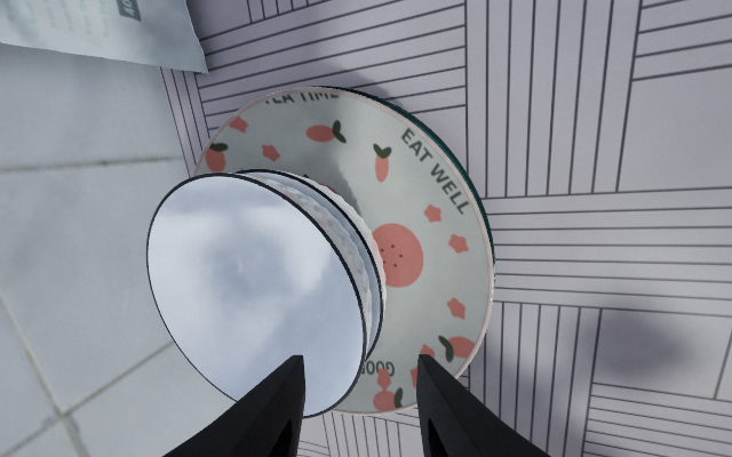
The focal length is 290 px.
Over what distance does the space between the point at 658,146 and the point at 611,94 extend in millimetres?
35

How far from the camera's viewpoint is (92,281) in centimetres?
19.3

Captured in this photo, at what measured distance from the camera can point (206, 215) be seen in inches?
5.80

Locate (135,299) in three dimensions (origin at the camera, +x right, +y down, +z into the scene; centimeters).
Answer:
(-17.3, 5.4, 21.7)

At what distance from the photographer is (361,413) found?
18.2 cm

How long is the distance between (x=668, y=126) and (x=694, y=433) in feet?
0.619

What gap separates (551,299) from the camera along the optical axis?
18.3cm

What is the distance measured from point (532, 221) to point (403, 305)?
0.093 m

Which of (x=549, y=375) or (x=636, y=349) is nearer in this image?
(x=636, y=349)

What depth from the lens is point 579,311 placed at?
179mm

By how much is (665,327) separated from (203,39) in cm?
35.2

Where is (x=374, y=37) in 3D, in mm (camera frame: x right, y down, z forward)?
(5, -114, 172)

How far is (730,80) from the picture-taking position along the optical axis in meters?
0.130

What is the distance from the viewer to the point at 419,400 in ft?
0.253

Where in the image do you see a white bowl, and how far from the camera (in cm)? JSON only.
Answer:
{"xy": [248, 265], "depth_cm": 17.4}

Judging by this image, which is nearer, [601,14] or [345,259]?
[345,259]

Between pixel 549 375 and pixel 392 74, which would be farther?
pixel 549 375

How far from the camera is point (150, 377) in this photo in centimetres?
22.5
